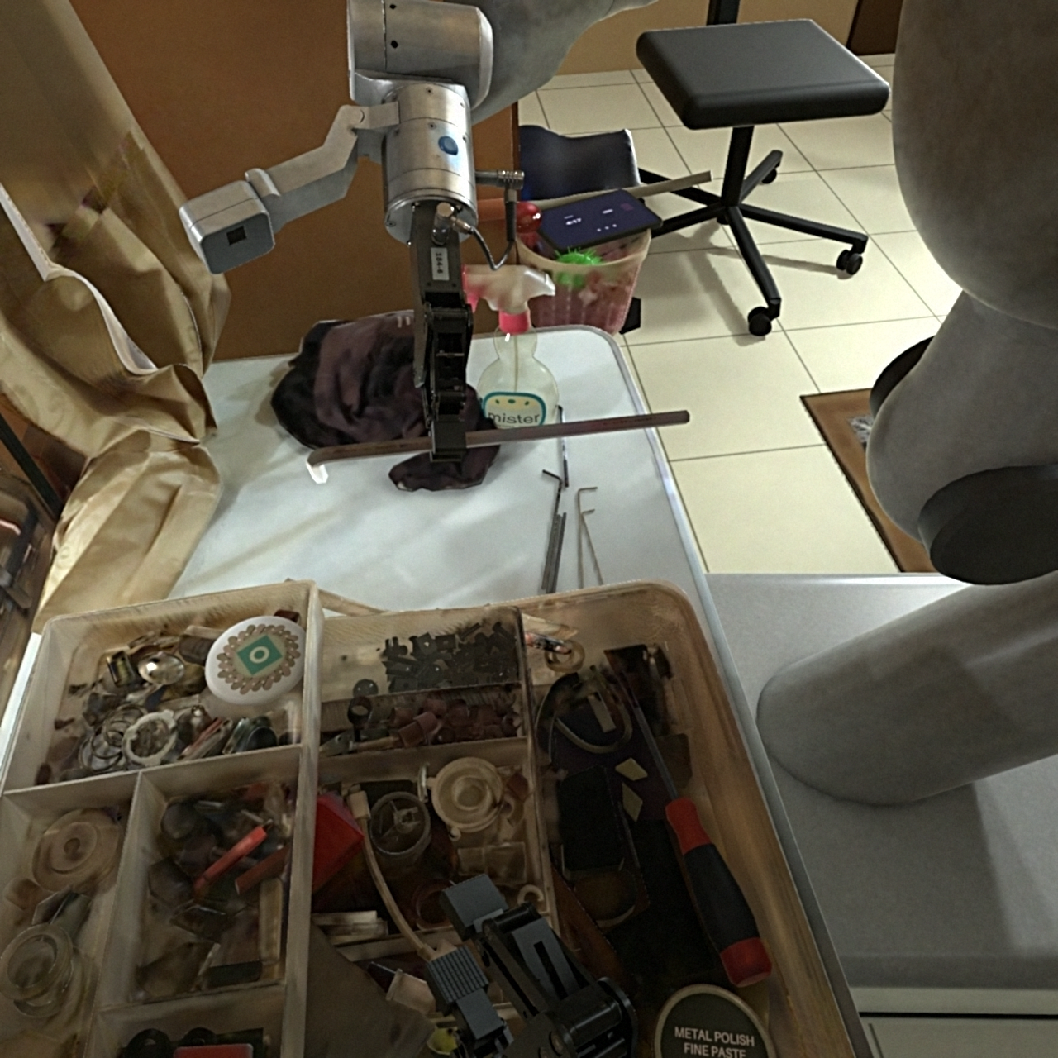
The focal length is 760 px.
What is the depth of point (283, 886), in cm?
37.5
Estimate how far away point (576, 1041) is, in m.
0.21
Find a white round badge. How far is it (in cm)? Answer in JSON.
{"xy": [269, 657], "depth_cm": 43.7}
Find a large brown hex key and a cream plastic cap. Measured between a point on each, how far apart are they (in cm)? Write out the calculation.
Large brown hex key: at (584, 425), depth ≈ 45.5 cm
Cream plastic cap: at (474, 784), depth ≈ 44.8 cm
Difference in the image plane ≈ 22.4 cm
Depth difference = 45.5 − 44.8 = 0.7 cm
Distance = √(difference in the image plane² + depth difference²) = √(22.4² + 0.7²) = 22.4 cm
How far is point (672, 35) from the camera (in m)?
1.78
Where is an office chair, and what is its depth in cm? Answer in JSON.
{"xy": [731, 92], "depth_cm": 156.1}
